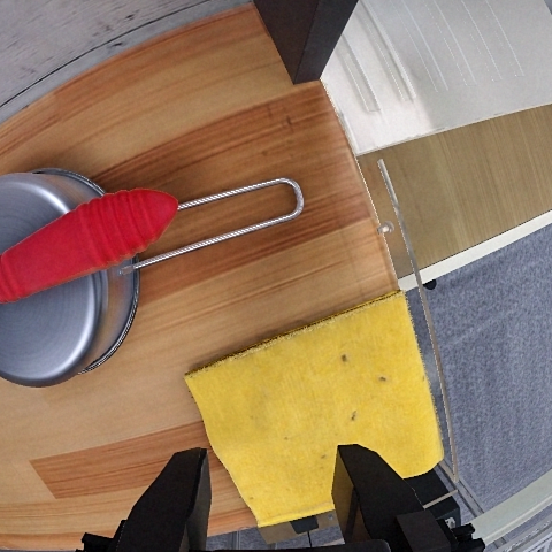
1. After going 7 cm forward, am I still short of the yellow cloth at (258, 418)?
Nope.
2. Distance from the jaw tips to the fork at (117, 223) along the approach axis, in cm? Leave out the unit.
1.1
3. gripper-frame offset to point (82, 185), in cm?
left by 8.0; up by 10.1; forward by 4.3
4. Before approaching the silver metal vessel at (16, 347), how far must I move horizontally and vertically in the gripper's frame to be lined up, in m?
left by 0.104; up by 0.035
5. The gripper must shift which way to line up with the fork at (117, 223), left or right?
left
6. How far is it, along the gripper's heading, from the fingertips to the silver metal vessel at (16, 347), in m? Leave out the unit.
0.020
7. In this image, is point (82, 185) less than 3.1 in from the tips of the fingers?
Nope.
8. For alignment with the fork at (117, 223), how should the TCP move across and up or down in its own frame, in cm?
left by 5.0; up by 8.3
